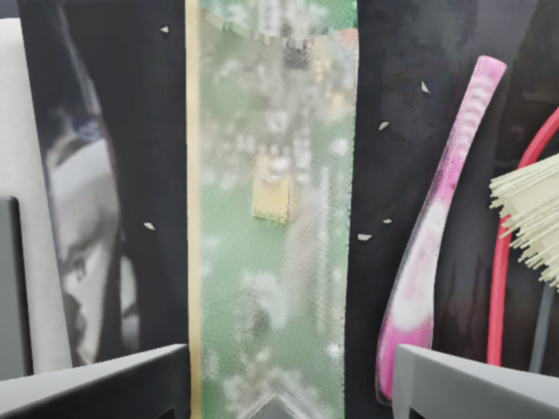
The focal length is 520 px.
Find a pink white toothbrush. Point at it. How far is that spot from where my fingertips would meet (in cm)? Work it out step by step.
Where the fingertips would meet: pixel (292, 373), depth ≈ 10.7 cm
Pink white toothbrush: pixel (406, 316), depth ≈ 16.4 cm
Forward = object depth - fingertip depth = 16.4 - 10.7 = 5.7 cm
Right of the fingertips ≈ 3.6 cm
Down from the fingertips ≈ -0.3 cm
Distance = √(forward² + right² + down²) = √(5.7² + 3.6² + (-0.3)²) = 6.7 cm
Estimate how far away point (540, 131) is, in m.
0.164
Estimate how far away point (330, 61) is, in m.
0.102
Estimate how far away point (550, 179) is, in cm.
14.2
